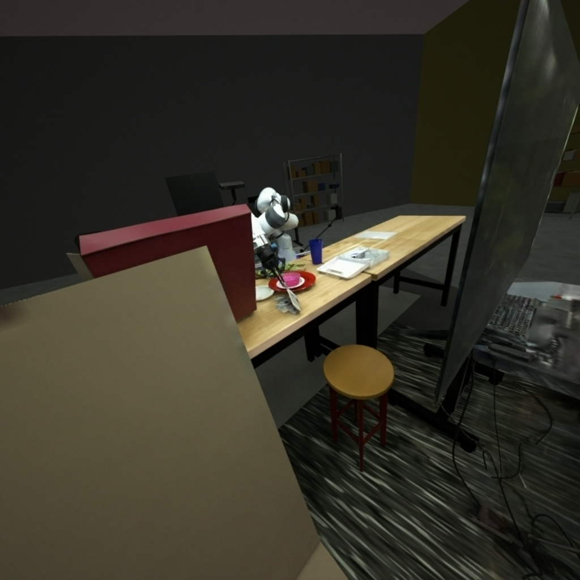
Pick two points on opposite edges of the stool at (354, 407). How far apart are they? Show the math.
Actual size ~ 29.8 cm
Endpoints: (330, 411), (387, 404)
Size in the image = sqrt((387 - 330)**2 + (411 - 404)**2) = 57 px
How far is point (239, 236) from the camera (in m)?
0.753
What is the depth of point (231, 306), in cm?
87.8
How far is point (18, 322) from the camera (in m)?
0.412
